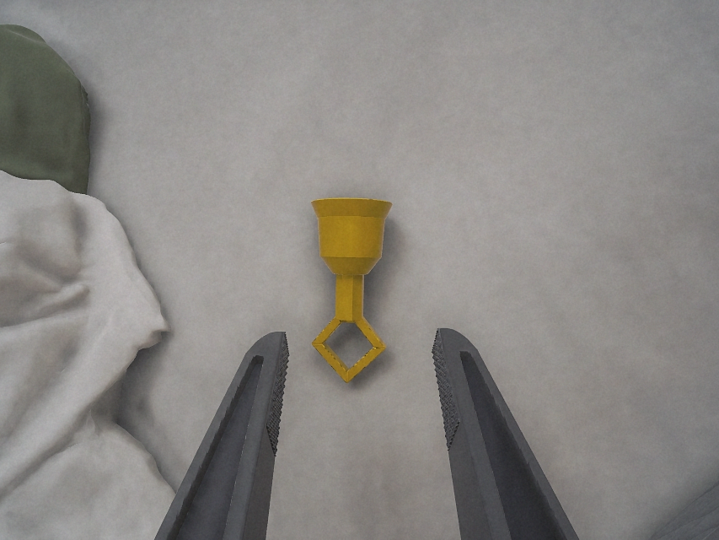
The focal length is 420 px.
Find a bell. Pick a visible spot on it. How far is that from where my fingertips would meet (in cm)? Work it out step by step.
Where the fingertips would meet: pixel (359, 344), depth ≈ 10.4 cm
Bell: pixel (352, 246), depth ≈ 13.1 cm
Forward = object depth − fingertip depth = 13.1 − 10.4 = 2.7 cm
Right of the fingertips ≈ -0.2 cm
Down from the fingertips ≈ -2.6 cm
Total distance = √(forward² + right² + down²) = √(2.7² + (-0.2)² + (-2.6)²) = 3.8 cm
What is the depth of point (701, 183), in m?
0.135
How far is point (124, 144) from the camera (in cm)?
17.9
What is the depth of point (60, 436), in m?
0.135
